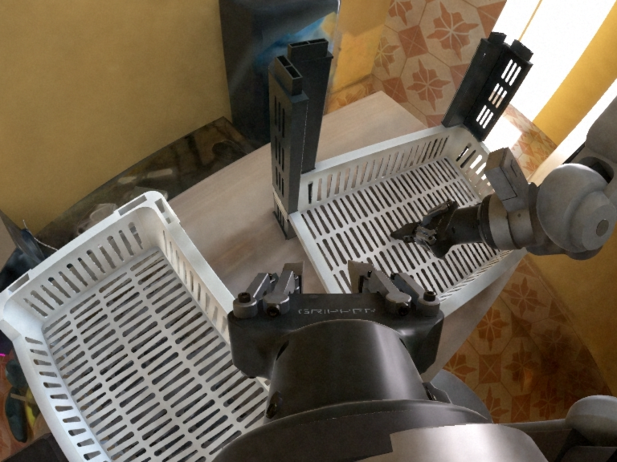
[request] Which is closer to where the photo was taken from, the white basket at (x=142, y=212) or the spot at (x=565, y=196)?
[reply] the spot at (x=565, y=196)
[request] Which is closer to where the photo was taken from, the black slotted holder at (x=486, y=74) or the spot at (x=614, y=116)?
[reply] the spot at (x=614, y=116)
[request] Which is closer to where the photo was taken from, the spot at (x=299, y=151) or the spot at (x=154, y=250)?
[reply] the spot at (x=299, y=151)
